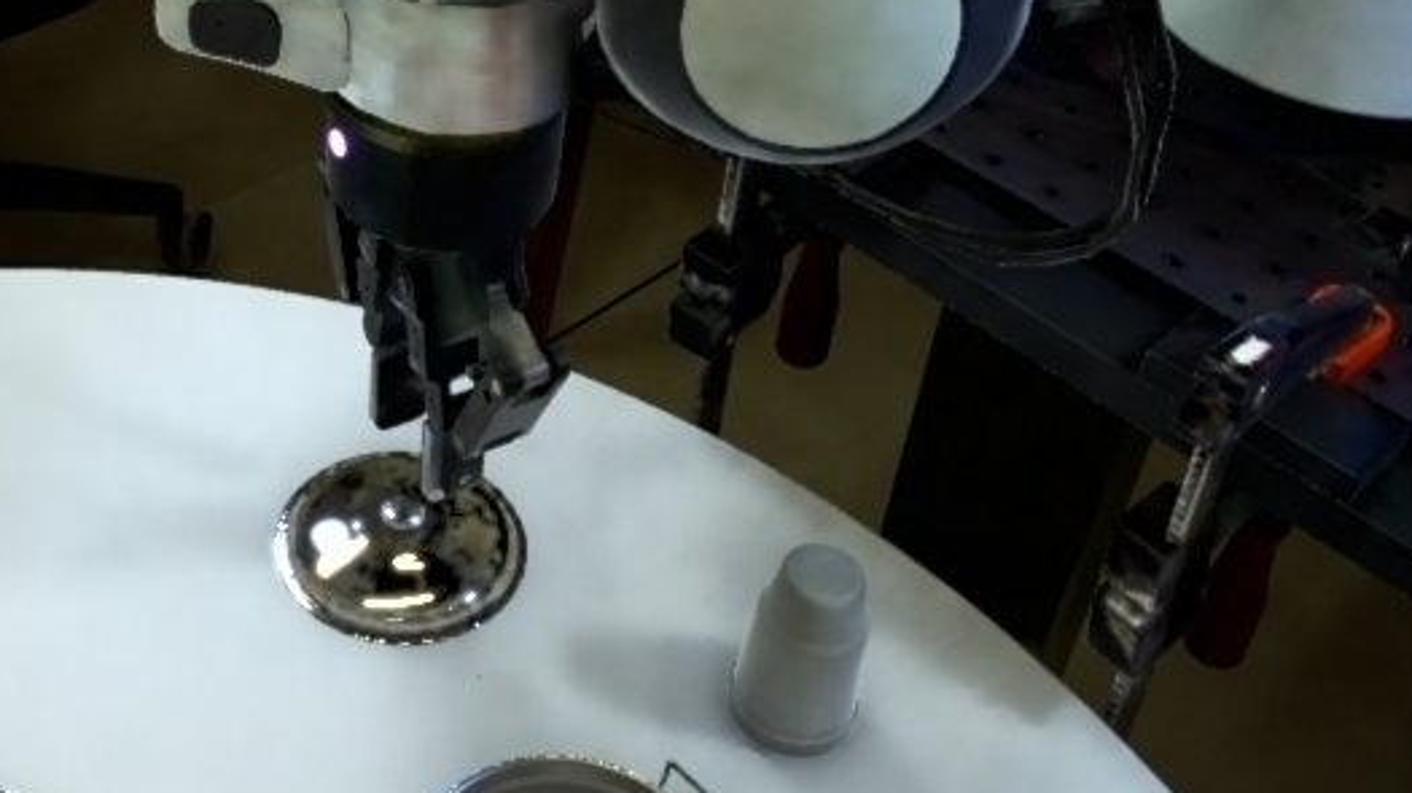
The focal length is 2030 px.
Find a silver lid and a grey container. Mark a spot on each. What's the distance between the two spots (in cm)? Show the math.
Silver lid: pixel (426, 563), depth: about 74.3 cm
Grey container: pixel (813, 700), depth: about 68.3 cm
Gap in the image plane: about 13.5 cm
Depth gap = 74.3 - 68.3 = 6.0 cm
Distance = sqrt(gap in the image plane^2 + depth gap^2) = sqrt(13.5^2 + 6.0^2) = 14.8 cm
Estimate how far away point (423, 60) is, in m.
0.575
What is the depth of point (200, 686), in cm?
71.1
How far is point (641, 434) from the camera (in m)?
0.818
